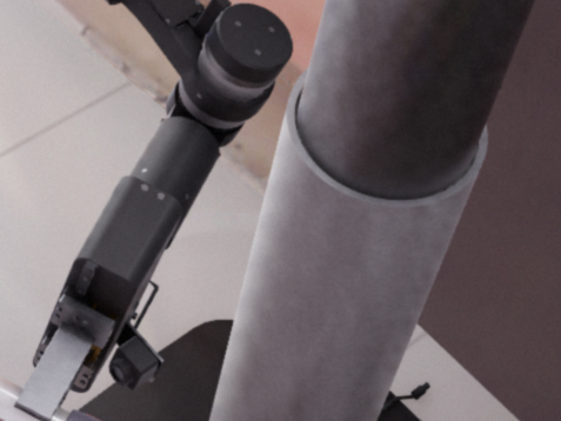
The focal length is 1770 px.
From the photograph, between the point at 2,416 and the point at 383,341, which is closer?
the point at 2,416

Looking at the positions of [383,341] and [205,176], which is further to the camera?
[383,341]

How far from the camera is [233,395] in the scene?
6.151 feet

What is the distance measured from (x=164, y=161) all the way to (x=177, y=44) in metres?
0.09

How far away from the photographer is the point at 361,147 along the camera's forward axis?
4.828ft

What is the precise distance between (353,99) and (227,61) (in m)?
0.27

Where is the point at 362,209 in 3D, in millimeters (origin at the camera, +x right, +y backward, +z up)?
(70, -1517, 0)

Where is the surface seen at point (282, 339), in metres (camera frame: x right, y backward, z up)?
(0.002, -1.720, -0.125)

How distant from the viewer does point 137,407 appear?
2.26 metres

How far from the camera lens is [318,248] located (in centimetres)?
158.5

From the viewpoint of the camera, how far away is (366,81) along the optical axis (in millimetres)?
1412

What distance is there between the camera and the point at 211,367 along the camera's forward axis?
2310mm

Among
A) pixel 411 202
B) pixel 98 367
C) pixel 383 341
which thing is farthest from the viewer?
pixel 383 341

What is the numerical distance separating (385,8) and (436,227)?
0.28 metres

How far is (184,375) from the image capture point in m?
2.30

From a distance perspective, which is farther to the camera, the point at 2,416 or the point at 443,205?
the point at 443,205

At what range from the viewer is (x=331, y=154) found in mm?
1503

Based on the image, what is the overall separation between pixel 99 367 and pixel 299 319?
54.1cm

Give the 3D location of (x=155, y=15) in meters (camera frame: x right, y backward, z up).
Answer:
(-0.086, -1.229, 0.135)

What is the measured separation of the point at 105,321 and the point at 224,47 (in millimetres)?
211

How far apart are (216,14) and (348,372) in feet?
2.02

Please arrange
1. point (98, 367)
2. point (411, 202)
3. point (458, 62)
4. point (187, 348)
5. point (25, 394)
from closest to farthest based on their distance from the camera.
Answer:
point (25, 394) < point (98, 367) < point (458, 62) < point (411, 202) < point (187, 348)

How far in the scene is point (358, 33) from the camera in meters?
1.38
